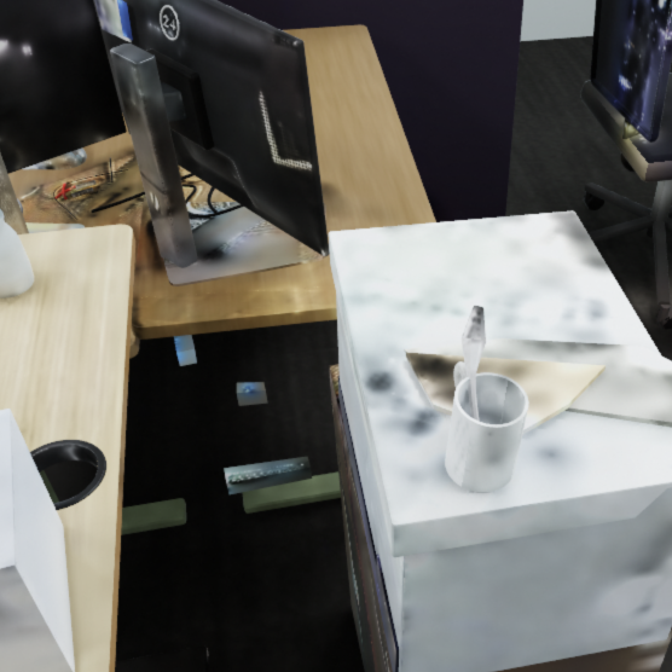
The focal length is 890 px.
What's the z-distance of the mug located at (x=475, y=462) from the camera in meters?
Approximately 0.790 meters
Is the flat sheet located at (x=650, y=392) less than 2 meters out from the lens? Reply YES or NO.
YES
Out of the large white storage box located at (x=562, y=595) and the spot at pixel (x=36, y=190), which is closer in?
The large white storage box located at (x=562, y=595)
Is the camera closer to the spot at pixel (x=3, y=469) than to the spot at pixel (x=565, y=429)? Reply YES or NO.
YES
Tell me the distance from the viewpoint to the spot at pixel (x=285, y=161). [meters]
Approximately 1.297 meters
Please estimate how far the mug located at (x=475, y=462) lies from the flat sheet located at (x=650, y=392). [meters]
Approximately 0.238 meters
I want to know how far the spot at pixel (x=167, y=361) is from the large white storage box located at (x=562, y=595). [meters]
Approximately 1.726 meters
